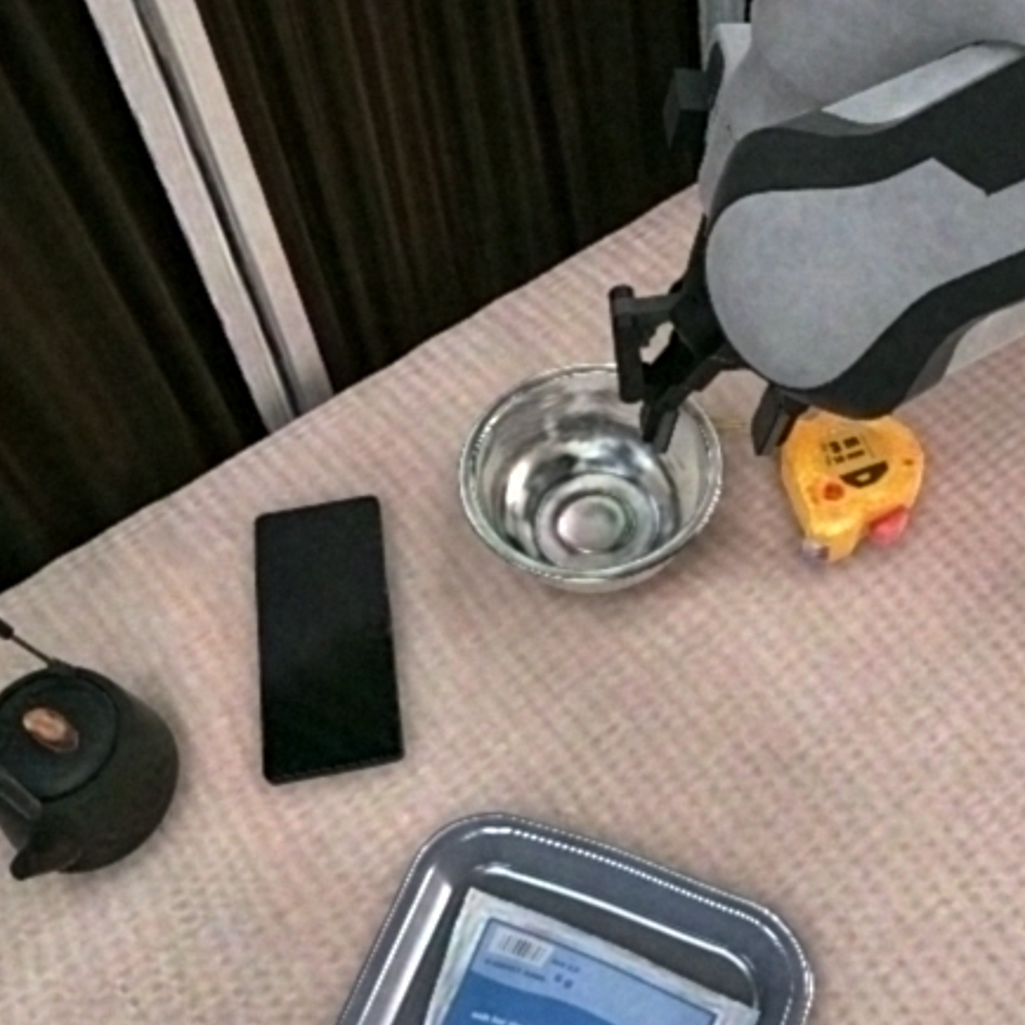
Q: Tell me how wide the black smartphone at <312, 653> is. Report lengths in meters.
A: 0.072 m
Q: Estimate the distance between the camera and the yellow tape measure at <865, 482>. Report lengths in meters.
A: 0.826 m
Q: Which of these two is further from the camera: the black teapot at <102, 818>, the steel bowl at <537, 506>?
A: the steel bowl
